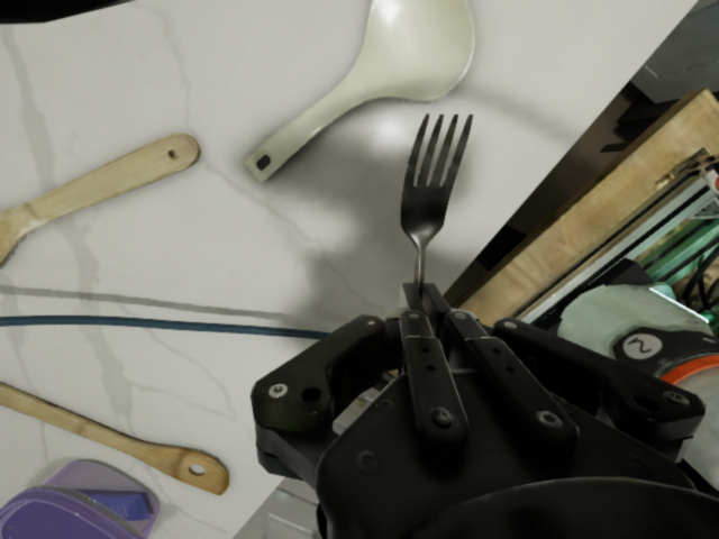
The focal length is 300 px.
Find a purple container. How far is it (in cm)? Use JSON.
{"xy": [120, 487], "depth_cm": 37.2}
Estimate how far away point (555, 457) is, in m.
0.07
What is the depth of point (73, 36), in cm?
22.3
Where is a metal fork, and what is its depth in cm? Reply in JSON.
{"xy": [417, 216], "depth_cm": 15.6}
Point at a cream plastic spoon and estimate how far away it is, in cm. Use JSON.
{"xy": [430, 35], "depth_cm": 21.1}
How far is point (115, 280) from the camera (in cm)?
29.3
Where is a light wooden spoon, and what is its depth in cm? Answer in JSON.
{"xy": [42, 208], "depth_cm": 26.2}
